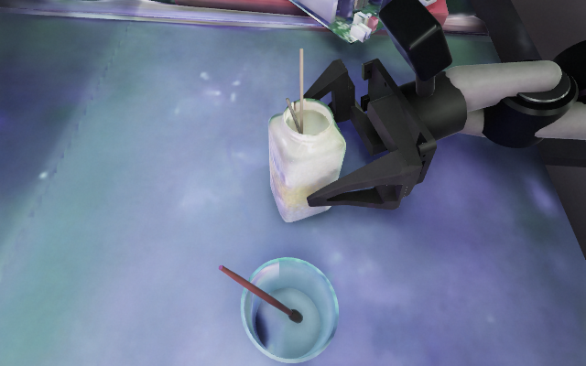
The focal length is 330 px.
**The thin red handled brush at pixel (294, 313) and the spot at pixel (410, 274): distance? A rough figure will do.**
12 cm

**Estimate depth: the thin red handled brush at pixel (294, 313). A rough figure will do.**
26 cm

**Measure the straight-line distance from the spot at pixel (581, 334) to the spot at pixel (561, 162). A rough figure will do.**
66 cm

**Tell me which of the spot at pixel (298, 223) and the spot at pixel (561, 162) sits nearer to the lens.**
the spot at pixel (298, 223)

